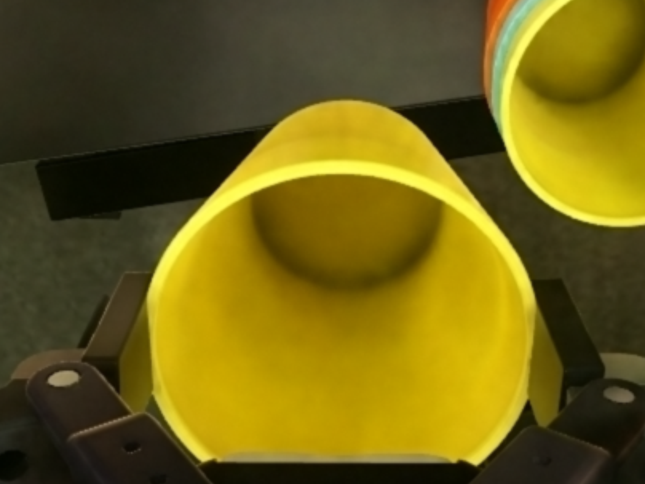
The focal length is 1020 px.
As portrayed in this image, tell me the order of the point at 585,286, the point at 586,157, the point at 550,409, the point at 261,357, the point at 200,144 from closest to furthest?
the point at 550,409 < the point at 261,357 < the point at 586,157 < the point at 200,144 < the point at 585,286

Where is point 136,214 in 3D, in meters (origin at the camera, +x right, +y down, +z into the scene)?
(-0.226, -0.033, 1.246)

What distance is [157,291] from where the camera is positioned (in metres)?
0.197

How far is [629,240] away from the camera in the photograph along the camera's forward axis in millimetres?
1250

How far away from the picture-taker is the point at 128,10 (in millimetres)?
406

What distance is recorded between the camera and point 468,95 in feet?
1.374

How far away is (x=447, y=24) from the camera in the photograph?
0.406 m

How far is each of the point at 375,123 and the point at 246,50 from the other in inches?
7.57

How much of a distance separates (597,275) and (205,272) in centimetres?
110.2

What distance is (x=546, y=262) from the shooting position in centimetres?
126.5

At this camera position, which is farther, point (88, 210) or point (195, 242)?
point (88, 210)

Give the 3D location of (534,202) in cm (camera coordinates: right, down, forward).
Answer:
(25.7, -4.8, 123.0)

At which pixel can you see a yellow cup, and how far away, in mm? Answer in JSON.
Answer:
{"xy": [382, 256], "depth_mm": 282}

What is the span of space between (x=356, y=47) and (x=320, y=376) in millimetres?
196

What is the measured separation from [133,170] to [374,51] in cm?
74.9

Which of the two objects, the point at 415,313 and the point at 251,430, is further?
the point at 415,313

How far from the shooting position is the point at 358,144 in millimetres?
202

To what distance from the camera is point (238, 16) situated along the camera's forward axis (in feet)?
1.334
